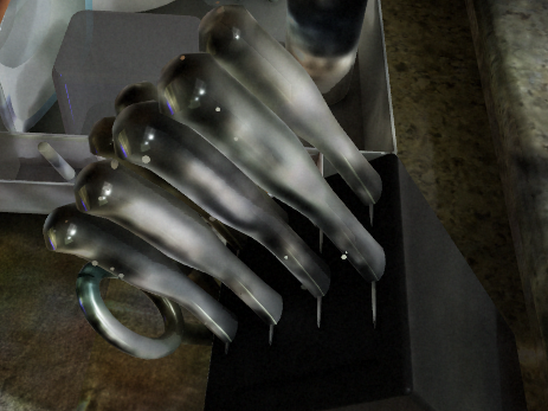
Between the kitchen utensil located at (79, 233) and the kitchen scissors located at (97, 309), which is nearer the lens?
The kitchen utensil is in front.
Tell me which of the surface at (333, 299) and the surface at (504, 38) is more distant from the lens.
Farther: the surface at (504, 38)
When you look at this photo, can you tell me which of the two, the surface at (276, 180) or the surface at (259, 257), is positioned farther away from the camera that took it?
I think the surface at (259, 257).
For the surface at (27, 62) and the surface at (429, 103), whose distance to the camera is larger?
That's the surface at (429, 103).
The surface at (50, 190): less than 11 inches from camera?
no
